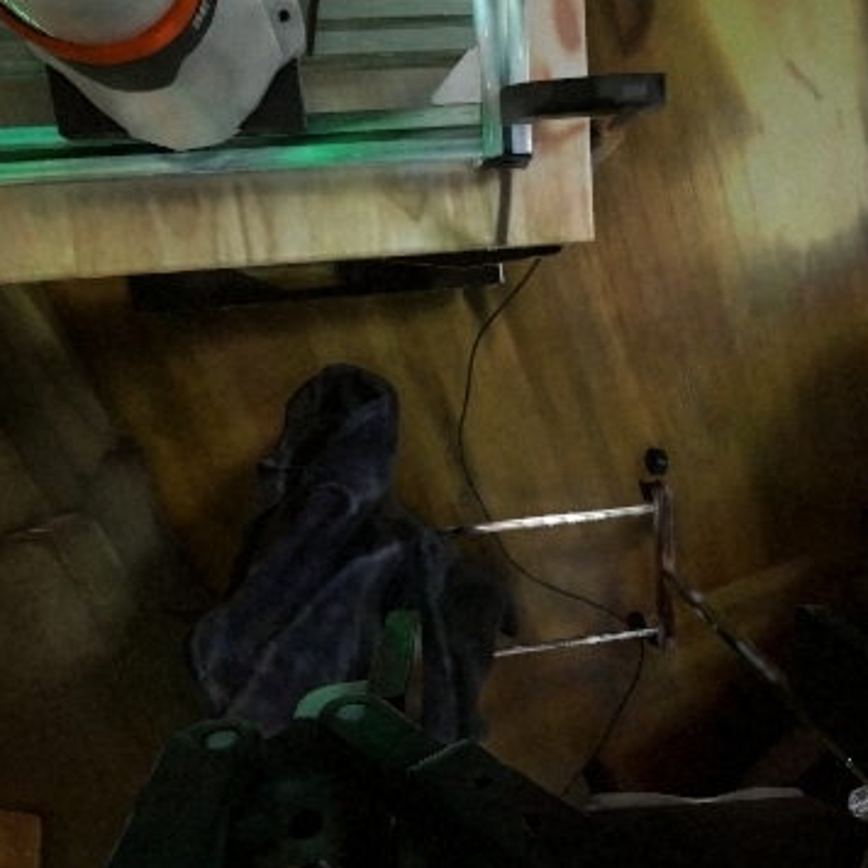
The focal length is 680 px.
> Homework: in the wrist camera image, how far above or below the gripper axis is the spot at (210, 8)?
(A) up: 239 millimeters (B) down: 239 millimeters
A
> Must the jaws be moved left so they line up with the spot at (210, 8)?
(A) No (B) Yes
B
> I need the approach-axis distance from the fingertips to the spot at (210, 8).
(A) 1337 millimeters (B) 631 millimeters (C) 141 millimeters (D) 298 millimeters
D
